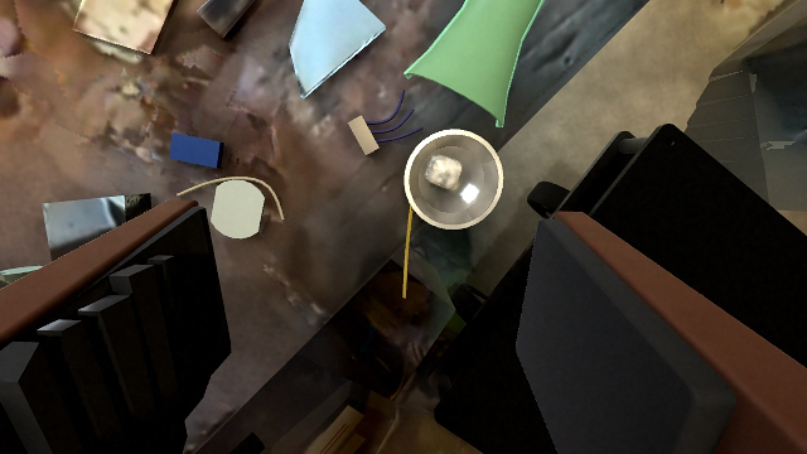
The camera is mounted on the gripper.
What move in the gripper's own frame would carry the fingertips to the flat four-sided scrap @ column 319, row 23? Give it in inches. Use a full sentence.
Go 1.0 inches to the left, 1.8 inches up and 4.3 inches forward.

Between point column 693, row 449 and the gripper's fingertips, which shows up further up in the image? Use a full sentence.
In the image, the gripper's fingertips appear further up.

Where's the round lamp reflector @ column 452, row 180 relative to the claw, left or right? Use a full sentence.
In the photo, the round lamp reflector @ column 452, row 180 is found to the right of the gripper.

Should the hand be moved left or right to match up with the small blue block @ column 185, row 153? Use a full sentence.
The small blue block @ column 185, row 153 lies to the gripper's left.

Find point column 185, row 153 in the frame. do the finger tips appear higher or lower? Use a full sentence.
In the frame, the finger tips appear lower than point column 185, row 153.

